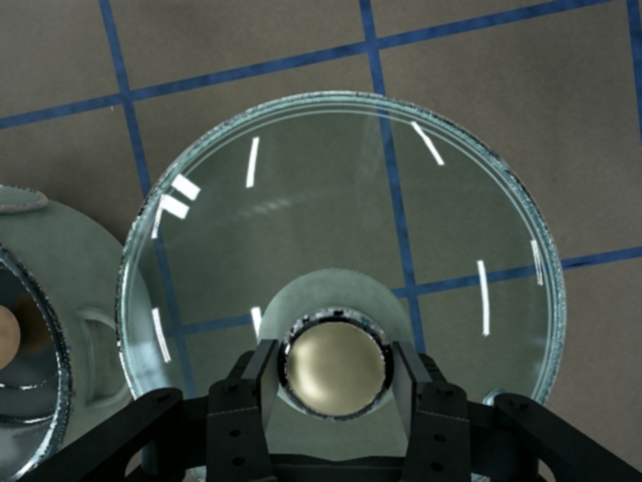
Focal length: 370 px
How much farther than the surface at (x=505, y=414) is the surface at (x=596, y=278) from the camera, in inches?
Estimated 10.4 inches.
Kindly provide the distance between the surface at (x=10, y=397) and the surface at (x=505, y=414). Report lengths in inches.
Close to 17.2 inches.
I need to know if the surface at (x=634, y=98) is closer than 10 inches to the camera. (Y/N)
N.
